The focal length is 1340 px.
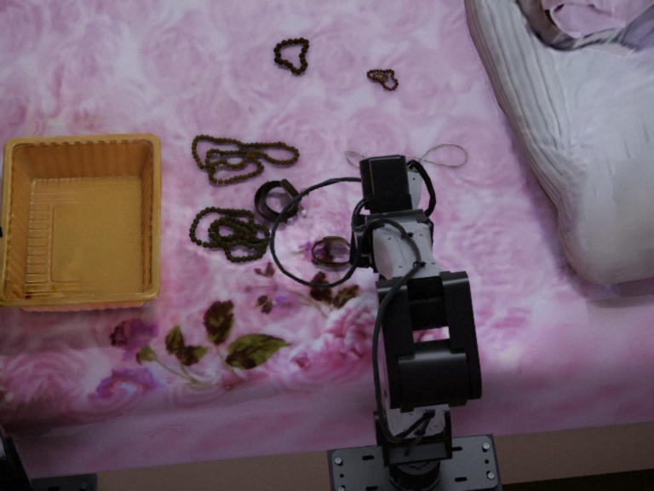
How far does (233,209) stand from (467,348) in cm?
66.0

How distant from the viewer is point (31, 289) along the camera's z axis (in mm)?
1810

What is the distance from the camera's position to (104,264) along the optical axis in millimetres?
1837

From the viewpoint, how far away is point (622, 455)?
7.050 feet

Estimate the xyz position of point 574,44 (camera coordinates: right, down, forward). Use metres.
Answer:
(0.344, -0.279, 1.870)

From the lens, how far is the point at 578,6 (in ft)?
6.050

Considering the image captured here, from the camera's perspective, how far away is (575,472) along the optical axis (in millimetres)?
2201

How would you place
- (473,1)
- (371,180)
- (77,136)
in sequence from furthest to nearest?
(473,1)
(77,136)
(371,180)

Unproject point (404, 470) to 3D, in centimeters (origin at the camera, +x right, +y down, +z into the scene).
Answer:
(9.1, 26.6, 159.4)

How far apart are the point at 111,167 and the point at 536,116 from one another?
1.964 ft

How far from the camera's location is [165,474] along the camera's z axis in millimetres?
2024

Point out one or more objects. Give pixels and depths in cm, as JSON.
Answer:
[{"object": "gold wristwatch", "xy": [341, 243], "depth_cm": 183.6}, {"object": "yellow-tan tray", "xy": [54, 251], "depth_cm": 184.3}, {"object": "brown bead necklace", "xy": [210, 175], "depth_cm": 191.8}, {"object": "dark bead necklace", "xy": [226, 247], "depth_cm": 185.4}, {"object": "dark bead bracelet", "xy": [275, 49], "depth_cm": 203.0}, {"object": "dark wristwatch", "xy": [287, 185], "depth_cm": 186.7}]

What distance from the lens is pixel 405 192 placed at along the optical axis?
1598 millimetres

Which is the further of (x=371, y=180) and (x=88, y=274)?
(x=88, y=274)

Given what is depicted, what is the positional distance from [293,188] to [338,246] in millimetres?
103

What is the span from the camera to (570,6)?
6.076ft

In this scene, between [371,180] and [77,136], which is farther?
[77,136]

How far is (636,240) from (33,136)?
2.734ft
